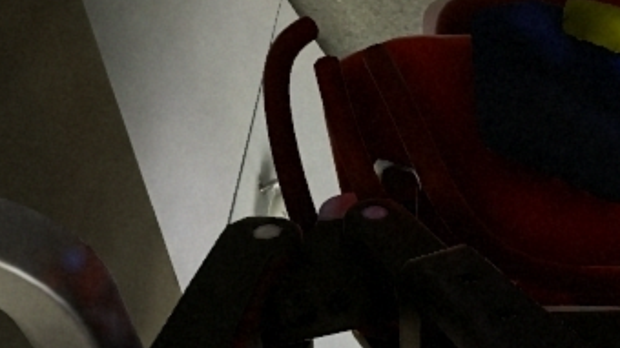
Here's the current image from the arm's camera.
Input: the camera and the surface at (527, 319) more than 2 inches apart? Answer yes or no.
Output: Yes
Input: nearer the camera? the surface at (13, 214) or the surface at (157, 68)
Output: The surface at (13, 214)
Input: How much distance separates the camera from the surface at (20, 55)? Roughly is fine.
Output: ~5 inches
Input: Let me know the depth of the surface at (513, 153). Roughly is fine.
Output: ~5 inches
Input: distance from camera to the surface at (234, 234)? Roughly is fine.
Output: ~5 inches
Input: What's the depth to the surface at (236, 281)? Roughly is fine.
Output: ~4 inches
